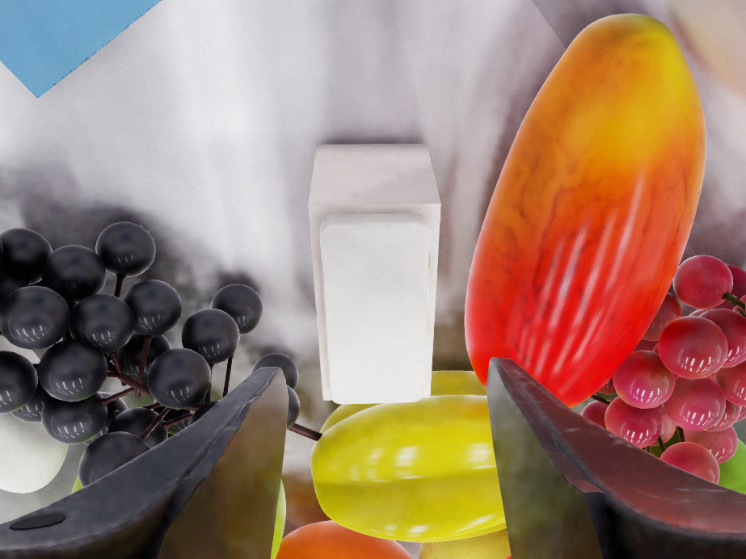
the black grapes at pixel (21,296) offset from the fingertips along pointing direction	0.9 inches
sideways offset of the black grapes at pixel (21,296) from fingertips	left: 3.5 inches
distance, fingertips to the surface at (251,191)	3.1 inches
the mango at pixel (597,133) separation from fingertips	2.7 inches
